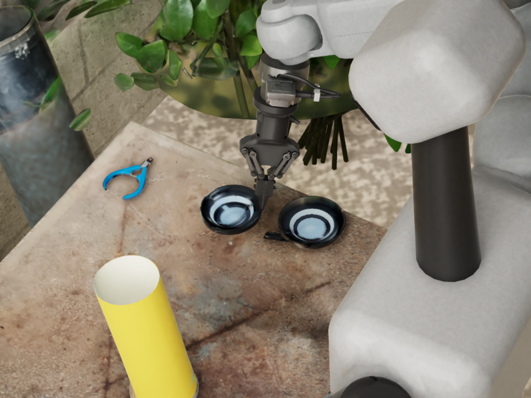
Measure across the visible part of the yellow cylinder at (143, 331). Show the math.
Actual size ≈ 8.9 cm
Opposite edges: (114, 341), (175, 321)
Apparent size = sqrt((175 - 114)^2 + (341 - 321)^2) = 64 px
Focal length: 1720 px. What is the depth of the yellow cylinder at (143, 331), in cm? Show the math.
Distance from the camera = focal length * actual size / apparent size = 1720 * 8.9 / 64 = 239.2 cm
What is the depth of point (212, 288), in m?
2.639
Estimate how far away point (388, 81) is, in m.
1.735
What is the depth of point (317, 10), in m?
2.477
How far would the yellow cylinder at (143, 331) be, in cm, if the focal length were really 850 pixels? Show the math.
Distance from the camera = focal length * actual size / apparent size = 850 * 8.9 / 64 = 118.2 cm
